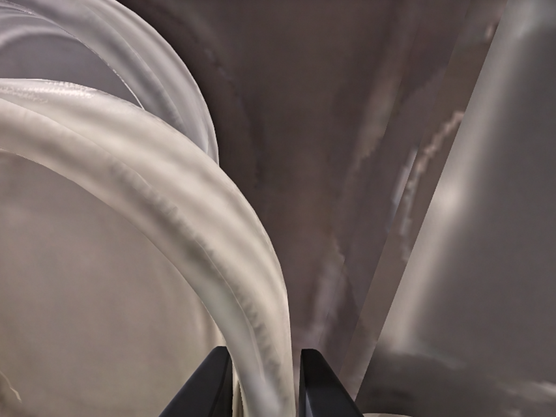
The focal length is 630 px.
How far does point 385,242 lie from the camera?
15.7 cm

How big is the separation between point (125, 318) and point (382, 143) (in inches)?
2.93

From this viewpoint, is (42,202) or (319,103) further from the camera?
(319,103)

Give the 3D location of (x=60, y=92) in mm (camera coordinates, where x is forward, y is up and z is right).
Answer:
(96, 18, -34)

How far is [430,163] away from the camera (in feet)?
0.47

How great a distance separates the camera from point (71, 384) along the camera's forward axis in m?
0.14

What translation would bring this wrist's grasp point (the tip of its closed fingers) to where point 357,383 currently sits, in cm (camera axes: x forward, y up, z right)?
(6.6, -2.0, 2.5)

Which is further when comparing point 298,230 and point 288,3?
point 298,230

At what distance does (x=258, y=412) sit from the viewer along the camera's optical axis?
0.10m

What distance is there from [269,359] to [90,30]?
81 millimetres

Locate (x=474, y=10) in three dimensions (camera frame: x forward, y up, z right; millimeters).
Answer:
(127, 40, 40)

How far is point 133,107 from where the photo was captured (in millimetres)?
107

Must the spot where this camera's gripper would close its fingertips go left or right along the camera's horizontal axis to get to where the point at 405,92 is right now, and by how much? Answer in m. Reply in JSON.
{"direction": "right", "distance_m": 0.032}

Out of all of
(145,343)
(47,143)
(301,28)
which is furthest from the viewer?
(301,28)

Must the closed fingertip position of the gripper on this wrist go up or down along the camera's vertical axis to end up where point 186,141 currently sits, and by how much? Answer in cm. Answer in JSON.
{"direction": "up", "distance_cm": 4.2}

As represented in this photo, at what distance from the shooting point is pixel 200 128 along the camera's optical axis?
0.15 m

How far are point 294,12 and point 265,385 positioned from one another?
9.3cm

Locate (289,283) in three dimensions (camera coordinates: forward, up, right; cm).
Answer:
(18.7, -2.2, 0.3)

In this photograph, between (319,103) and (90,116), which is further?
(319,103)

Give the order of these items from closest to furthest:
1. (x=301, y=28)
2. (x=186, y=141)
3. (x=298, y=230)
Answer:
(x=186, y=141), (x=301, y=28), (x=298, y=230)

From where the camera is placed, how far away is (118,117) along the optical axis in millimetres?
96

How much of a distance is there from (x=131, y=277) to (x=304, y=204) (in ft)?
0.21

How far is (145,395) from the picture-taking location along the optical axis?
137 mm

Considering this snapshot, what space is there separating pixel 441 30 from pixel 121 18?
0.07 metres

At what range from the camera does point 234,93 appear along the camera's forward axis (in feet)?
0.54

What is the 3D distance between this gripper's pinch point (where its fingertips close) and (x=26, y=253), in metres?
0.06
